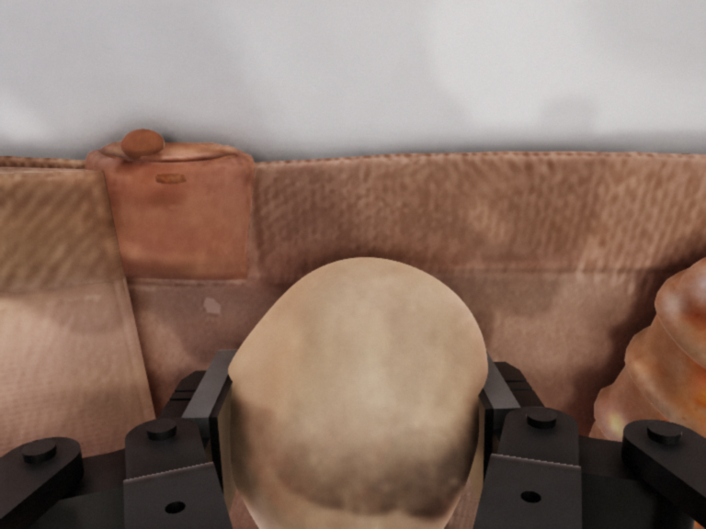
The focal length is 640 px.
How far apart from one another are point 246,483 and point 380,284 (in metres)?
0.045

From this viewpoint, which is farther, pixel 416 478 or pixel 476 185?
pixel 476 185

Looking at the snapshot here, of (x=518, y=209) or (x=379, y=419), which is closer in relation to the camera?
(x=379, y=419)

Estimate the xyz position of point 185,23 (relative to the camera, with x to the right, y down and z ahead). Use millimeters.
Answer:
(-32, -47, 124)

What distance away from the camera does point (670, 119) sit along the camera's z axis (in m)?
0.139

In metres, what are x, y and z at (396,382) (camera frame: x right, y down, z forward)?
(0.008, 0.020, 0.111)

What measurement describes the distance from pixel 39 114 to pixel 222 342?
0.066 meters

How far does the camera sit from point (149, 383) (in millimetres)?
172

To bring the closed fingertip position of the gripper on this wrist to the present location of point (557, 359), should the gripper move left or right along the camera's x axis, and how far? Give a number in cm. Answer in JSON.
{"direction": "right", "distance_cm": 5.3}

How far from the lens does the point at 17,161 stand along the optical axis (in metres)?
0.135

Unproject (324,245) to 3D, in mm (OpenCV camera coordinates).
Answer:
(-6, -4, 144)

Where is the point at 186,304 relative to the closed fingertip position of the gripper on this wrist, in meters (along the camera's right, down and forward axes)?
(-0.040, -0.020, 0.003)

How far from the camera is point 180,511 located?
0.081 meters

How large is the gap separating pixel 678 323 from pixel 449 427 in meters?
0.059

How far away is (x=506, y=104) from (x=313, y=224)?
0.048m

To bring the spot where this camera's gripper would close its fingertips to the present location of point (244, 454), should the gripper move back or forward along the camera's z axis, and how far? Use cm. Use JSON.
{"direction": "back", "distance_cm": 2.9}

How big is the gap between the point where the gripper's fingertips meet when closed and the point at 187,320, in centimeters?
4.4

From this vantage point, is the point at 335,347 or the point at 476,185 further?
the point at 476,185

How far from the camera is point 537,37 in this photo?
12.7cm

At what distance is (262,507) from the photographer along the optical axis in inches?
4.54

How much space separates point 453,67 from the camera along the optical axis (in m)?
0.130

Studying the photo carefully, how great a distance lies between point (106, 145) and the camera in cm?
13.2

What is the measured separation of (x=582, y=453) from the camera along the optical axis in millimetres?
108

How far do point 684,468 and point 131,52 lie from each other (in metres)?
0.121

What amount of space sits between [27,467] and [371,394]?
0.181ft
